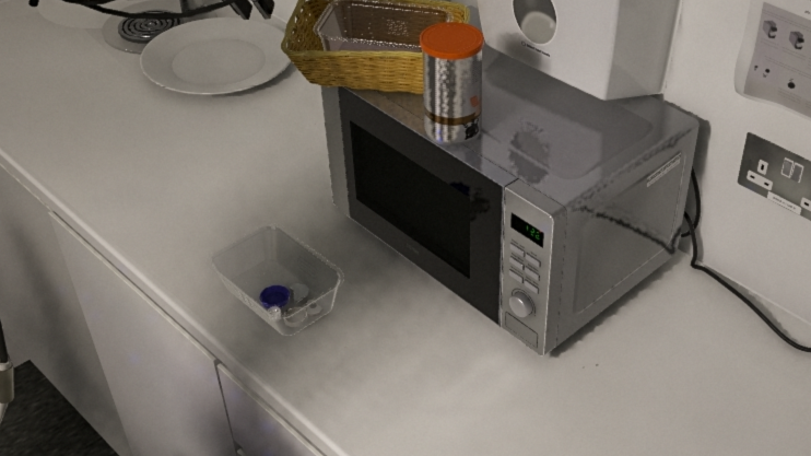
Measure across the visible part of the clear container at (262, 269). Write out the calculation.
Actual size ≈ 11.5 cm
Opposite edges: (249, 307), (303, 241)
Size in the image = √((303 − 249)² + (307 − 241)²) = 85 px
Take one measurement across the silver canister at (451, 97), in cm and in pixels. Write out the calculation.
Actual size ≈ 7.0 cm
Opposite edges: (424, 97), (482, 97)
Size in the image = 482 − 424 = 58 px
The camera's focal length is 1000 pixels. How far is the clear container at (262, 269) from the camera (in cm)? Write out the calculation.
Distance = focal length × actual size ÷ size in the image = 1000 × 11.5 ÷ 85 = 135.3 cm
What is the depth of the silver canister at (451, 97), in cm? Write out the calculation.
Distance = focal length × actual size ÷ size in the image = 1000 × 7.0 ÷ 58 = 120.7 cm
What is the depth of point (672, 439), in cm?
121.3
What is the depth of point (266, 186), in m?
1.558
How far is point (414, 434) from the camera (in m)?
1.200
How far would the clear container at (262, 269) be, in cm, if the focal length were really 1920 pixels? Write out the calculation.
Distance = focal length × actual size ÷ size in the image = 1920 × 11.5 ÷ 85 = 259.8 cm
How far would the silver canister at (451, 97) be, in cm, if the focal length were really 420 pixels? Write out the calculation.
Distance = focal length × actual size ÷ size in the image = 420 × 7.0 ÷ 58 = 50.7 cm
